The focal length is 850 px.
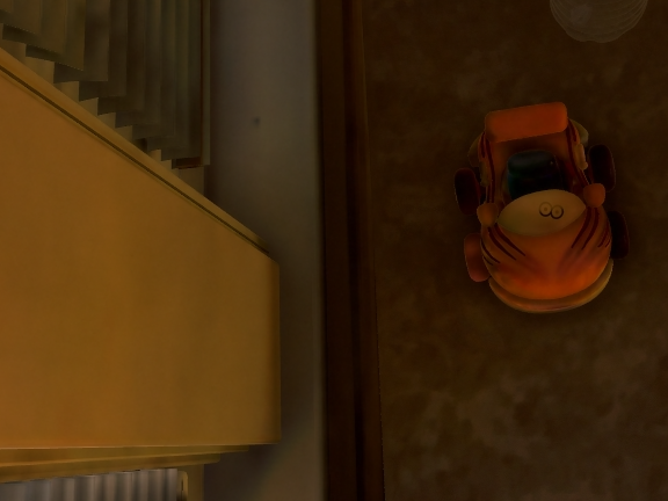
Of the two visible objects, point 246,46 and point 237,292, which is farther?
point 246,46

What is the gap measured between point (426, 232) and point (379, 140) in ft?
0.238

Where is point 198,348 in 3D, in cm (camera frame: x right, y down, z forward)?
(-7.2, 5.3, 45.9)

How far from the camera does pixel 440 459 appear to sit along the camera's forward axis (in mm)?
516

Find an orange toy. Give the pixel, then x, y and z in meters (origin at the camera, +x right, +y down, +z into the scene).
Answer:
(523, 233), at (0.107, -0.009, 0.472)

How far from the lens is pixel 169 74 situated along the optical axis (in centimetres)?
47.1

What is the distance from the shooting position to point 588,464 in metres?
0.494

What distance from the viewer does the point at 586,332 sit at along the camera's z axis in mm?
511

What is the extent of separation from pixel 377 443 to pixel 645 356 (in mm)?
566

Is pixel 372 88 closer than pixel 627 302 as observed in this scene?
No

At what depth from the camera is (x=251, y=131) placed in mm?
647

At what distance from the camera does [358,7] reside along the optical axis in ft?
3.694

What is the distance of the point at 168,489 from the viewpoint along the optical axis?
19.29 inches

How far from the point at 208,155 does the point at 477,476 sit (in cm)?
25.3

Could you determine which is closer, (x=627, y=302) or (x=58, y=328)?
(x=58, y=328)

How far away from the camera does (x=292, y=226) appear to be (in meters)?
0.623

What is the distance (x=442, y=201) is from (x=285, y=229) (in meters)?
0.129

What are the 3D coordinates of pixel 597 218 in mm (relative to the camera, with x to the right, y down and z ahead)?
(150, -18, 474)
